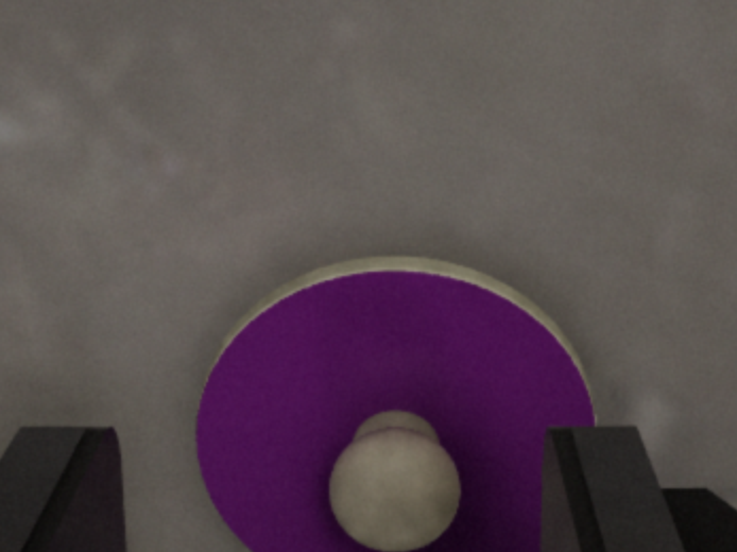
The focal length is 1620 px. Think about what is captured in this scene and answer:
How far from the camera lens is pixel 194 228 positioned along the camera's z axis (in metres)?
0.16

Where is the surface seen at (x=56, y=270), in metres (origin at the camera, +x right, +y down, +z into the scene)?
(-0.032, -0.001, 0.166)

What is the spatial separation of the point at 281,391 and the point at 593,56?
4.7cm

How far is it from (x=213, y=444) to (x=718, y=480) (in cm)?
5.5

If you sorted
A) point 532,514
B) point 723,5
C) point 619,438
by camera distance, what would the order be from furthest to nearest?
1. point 532,514
2. point 723,5
3. point 619,438

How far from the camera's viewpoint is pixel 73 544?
0.366 feet

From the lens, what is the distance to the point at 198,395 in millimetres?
173

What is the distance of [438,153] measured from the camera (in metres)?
0.16

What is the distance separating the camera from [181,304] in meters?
0.17

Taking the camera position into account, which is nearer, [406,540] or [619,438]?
[619,438]

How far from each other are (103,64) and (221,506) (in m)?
0.05

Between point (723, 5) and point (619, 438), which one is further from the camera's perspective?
point (723, 5)

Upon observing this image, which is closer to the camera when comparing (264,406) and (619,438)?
(619,438)

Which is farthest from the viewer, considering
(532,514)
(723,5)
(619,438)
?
(532,514)

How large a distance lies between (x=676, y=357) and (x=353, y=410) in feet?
0.11

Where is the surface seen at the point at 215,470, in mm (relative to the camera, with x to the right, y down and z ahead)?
(-16, 21, 173)

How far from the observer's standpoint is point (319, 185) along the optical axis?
161mm

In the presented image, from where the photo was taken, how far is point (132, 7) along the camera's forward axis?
153mm

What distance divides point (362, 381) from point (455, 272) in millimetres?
15

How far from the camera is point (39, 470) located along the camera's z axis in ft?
0.38

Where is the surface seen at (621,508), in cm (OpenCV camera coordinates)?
(1.7, 1.6, 10.9)

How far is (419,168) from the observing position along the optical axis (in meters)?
0.16
